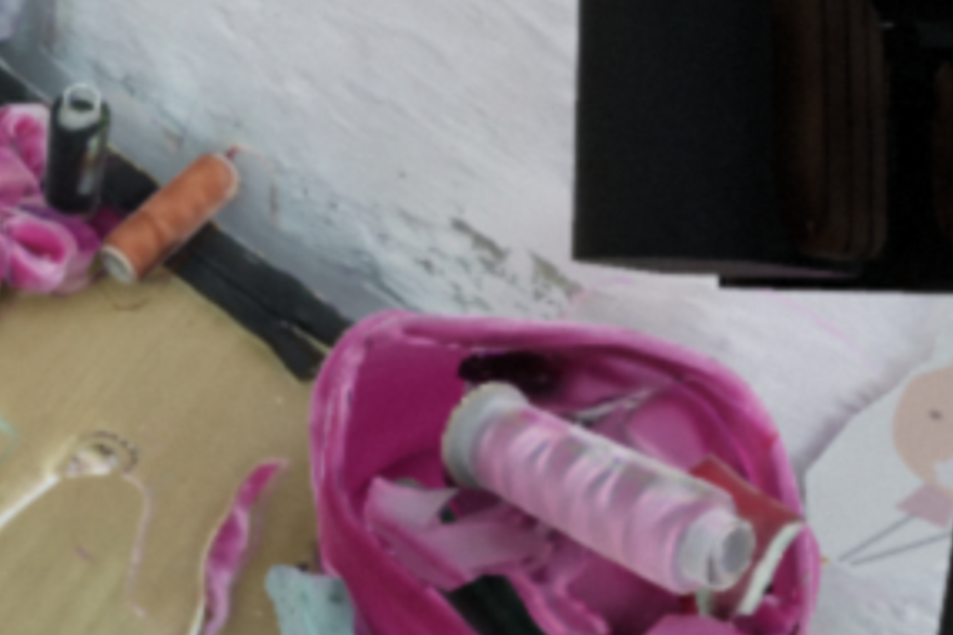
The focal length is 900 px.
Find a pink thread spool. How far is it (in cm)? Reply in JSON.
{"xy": [476, 442], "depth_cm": 16.8}
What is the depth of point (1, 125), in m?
0.271
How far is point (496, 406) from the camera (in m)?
0.172
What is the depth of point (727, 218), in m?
0.044
